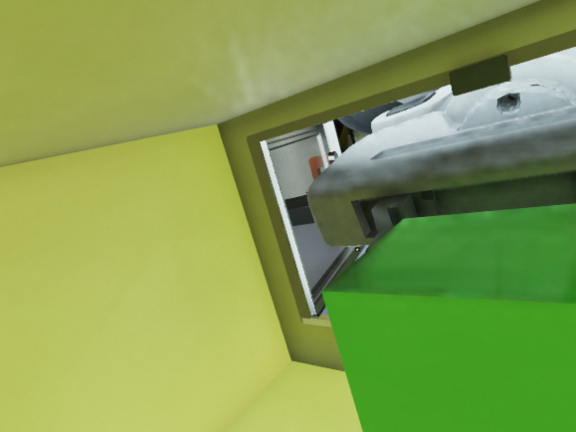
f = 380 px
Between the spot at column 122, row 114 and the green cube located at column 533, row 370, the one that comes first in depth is the green cube located at column 533, row 370.
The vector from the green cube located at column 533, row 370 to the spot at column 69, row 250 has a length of 14.9 cm.
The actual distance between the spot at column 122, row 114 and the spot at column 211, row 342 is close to 12.6 cm.
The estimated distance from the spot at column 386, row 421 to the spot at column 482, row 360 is 3.9 cm.
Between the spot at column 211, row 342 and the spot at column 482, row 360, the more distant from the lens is the spot at column 211, row 342.
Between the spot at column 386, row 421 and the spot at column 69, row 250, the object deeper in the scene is the spot at column 69, row 250.
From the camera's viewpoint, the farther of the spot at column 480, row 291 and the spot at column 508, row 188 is the spot at column 508, row 188.
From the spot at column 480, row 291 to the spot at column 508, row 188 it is 9.2 cm.
